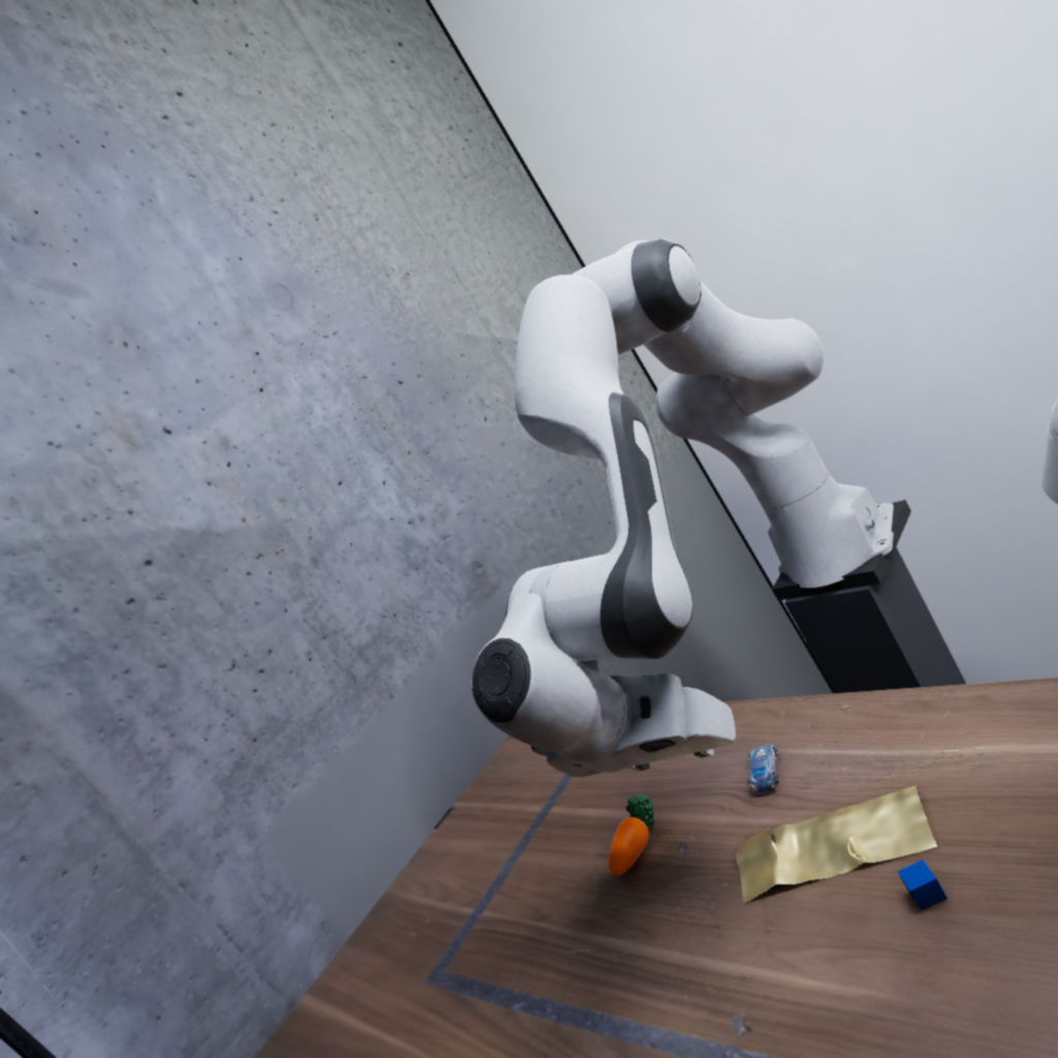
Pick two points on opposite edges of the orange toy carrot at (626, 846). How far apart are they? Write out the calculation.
Actual size ≈ 10.2 cm
Endpoints: (616, 875), (647, 795)
Apparent size = sqrt((647 - 616)^2 + (875 - 795)^2) = 86 px
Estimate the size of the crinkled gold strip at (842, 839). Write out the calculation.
Actual size ≈ 19.4 cm
Endpoints: (739, 869), (925, 816)
Apparent size = sqrt((925 - 739)^2 + (869 - 816)^2) = 193 px
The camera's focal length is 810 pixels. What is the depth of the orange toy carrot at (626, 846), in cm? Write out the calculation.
Depth = focal length * actual size / apparent size = 810 * 10.2 / 86 = 96.1 cm
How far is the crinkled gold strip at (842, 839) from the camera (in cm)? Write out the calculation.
Depth = focal length * actual size / apparent size = 810 * 19.4 / 193 = 81.4 cm
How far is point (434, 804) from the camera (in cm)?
129.9
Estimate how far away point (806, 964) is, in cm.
72.0
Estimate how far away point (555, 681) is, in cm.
69.1
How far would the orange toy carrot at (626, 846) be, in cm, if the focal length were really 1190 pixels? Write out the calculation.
Depth = focal length * actual size / apparent size = 1190 * 10.2 / 86 = 141.1 cm
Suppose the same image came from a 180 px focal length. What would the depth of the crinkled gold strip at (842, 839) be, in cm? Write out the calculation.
Depth = focal length * actual size / apparent size = 180 * 19.4 / 193 = 18.1 cm
